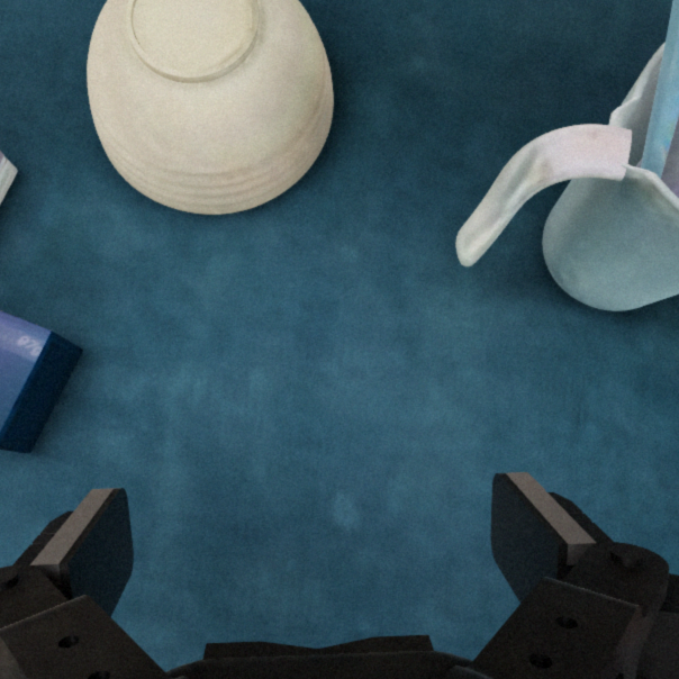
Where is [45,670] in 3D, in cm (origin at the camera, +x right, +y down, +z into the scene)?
(-3.4, 3.8, 6.8)

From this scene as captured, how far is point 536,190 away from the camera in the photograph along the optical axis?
0.702ft

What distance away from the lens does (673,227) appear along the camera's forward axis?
207 millimetres

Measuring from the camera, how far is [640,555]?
0.326 ft

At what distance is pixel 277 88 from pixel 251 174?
0.037m

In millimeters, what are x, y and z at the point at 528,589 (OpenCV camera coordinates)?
(37, 50, 123)

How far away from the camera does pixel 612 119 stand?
0.678 feet

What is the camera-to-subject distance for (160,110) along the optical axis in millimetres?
257

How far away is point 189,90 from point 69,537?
0.649 ft

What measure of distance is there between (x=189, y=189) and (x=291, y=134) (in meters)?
0.052

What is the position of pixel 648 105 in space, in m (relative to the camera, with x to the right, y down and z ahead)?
(0.116, -0.088, 0.251)

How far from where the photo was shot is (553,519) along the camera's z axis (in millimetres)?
118

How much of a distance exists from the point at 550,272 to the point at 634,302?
39mm

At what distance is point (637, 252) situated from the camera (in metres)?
0.232

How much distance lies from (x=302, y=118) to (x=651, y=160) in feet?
0.457

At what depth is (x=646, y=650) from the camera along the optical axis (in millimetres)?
97

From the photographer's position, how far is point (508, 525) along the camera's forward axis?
0.442 ft
